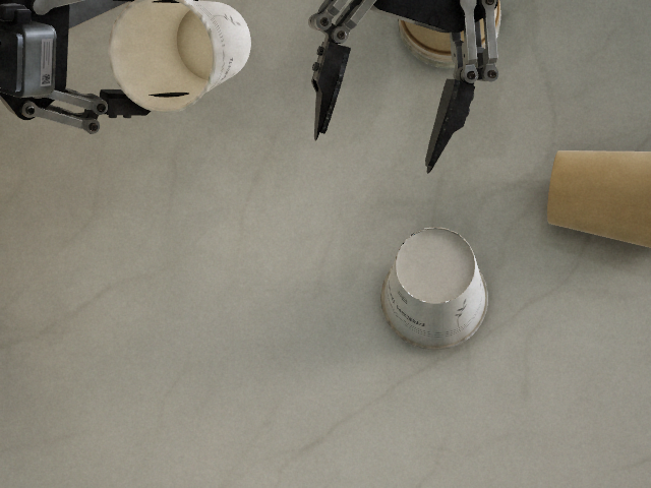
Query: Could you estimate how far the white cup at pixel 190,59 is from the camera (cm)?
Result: about 115.2 cm
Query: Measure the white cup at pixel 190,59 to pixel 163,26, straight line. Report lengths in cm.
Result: about 3.2 cm
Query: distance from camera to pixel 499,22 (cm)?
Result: about 124.1 cm
